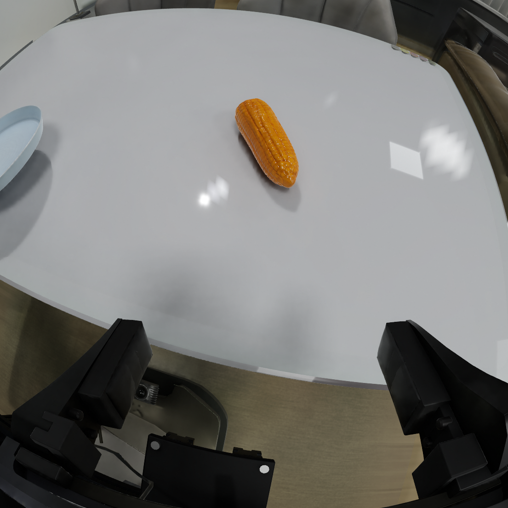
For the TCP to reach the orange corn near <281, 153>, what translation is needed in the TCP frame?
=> Right 1 inch, up 2 inches, forward 8 inches
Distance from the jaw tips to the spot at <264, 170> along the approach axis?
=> 8 inches
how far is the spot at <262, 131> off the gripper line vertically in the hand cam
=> Up 3 inches
